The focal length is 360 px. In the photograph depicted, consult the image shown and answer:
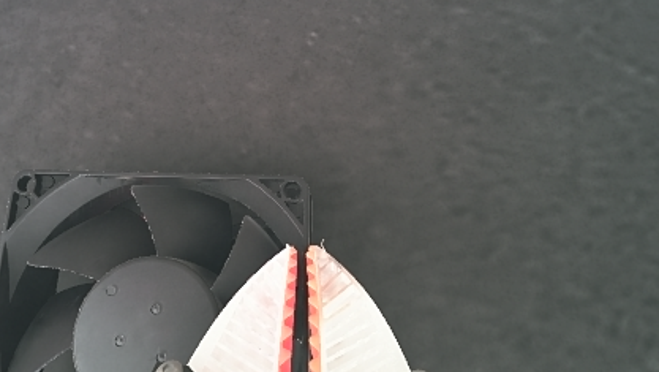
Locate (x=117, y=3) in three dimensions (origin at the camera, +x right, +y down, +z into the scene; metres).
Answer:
(-0.095, -0.080, 0.148)

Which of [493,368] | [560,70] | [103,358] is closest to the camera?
[103,358]

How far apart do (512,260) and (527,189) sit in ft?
0.090

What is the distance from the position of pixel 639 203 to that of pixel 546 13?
0.083m

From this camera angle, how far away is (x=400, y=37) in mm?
154

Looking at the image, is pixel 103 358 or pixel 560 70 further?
pixel 560 70

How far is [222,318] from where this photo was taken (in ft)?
0.248

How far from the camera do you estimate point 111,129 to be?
5.44 inches

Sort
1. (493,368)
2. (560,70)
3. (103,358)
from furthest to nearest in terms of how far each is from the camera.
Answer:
1. (560,70)
2. (493,368)
3. (103,358)

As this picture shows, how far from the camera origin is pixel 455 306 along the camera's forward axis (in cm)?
13.7

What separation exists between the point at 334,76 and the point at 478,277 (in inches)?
3.70

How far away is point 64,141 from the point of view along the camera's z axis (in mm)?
136

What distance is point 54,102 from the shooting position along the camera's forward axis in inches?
5.44

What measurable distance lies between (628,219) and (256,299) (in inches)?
5.56

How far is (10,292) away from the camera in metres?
0.099

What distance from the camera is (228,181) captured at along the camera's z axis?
10.7cm

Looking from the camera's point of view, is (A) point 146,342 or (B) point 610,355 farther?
(B) point 610,355

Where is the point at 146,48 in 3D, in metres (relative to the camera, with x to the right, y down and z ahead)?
(-0.080, -0.059, 0.145)

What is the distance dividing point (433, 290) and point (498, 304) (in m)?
0.023

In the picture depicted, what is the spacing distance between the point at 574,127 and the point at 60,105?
0.207 meters

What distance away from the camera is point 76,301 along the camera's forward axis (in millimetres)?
108

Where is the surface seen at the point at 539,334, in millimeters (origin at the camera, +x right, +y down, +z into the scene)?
(72, 52, 137)
